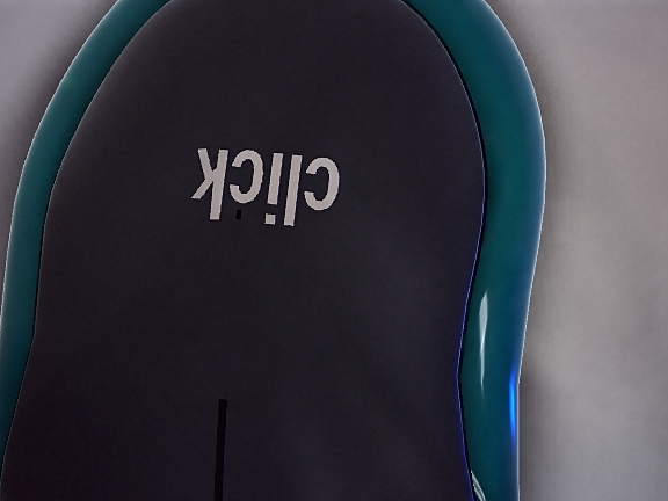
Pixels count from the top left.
Point (582, 483) lies at roughly 125 mm from the camera.
Point (226, 348) lies at roughly 97 mm from the camera.
Point (30, 171) lies at roughly 113 mm from the camera.
Point (495, 463) lies at roughly 101 mm from the camera.
Point (663, 415) lies at roughly 125 mm from the camera.
